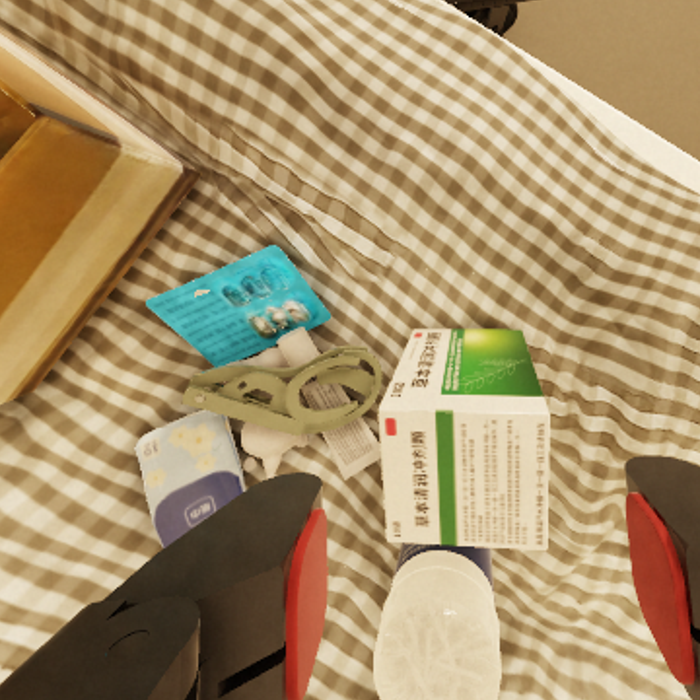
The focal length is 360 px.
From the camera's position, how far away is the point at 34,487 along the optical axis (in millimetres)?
309

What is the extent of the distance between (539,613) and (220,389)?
0.270m

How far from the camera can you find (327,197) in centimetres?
22.0

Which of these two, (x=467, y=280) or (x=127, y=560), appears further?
(x=127, y=560)

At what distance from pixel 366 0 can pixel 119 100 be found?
0.186 meters

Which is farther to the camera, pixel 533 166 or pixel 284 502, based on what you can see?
pixel 533 166

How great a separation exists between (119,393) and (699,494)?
0.320m

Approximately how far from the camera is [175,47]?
0.208m

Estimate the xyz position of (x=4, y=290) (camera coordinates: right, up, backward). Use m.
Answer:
(-0.153, 0.039, -0.218)

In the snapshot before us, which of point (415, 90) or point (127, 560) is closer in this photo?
point (415, 90)

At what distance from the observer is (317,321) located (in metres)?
0.277

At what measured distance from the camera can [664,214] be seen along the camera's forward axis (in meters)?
0.180

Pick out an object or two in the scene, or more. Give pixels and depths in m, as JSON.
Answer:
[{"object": "green white medicine box", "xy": [473, 426], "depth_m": 0.156}, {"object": "plastic jar", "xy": [436, 603], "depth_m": 0.212}]

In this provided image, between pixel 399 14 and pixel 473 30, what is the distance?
0.052 m

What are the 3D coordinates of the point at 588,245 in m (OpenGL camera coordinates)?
(0.154, 0.066, -0.191)

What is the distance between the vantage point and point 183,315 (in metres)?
0.275

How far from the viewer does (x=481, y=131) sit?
7.12 inches

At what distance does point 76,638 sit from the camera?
3.91 inches
